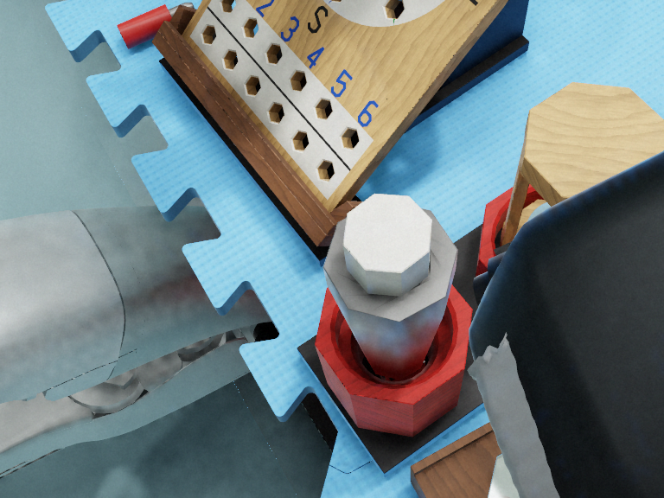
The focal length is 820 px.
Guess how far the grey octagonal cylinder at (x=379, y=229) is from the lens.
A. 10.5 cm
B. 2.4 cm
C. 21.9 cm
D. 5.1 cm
C. 21.9 cm
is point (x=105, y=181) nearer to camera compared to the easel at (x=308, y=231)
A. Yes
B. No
B. No
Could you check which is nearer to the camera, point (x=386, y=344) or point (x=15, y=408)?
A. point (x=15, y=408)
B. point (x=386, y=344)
B. point (x=386, y=344)
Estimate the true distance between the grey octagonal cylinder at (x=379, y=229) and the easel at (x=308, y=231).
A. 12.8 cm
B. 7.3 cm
A. 12.8 cm
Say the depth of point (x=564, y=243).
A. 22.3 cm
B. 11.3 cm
B. 11.3 cm
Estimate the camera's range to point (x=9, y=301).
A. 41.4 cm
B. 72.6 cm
A. 41.4 cm
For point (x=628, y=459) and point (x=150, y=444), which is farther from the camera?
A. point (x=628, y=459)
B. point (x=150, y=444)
B. point (x=150, y=444)
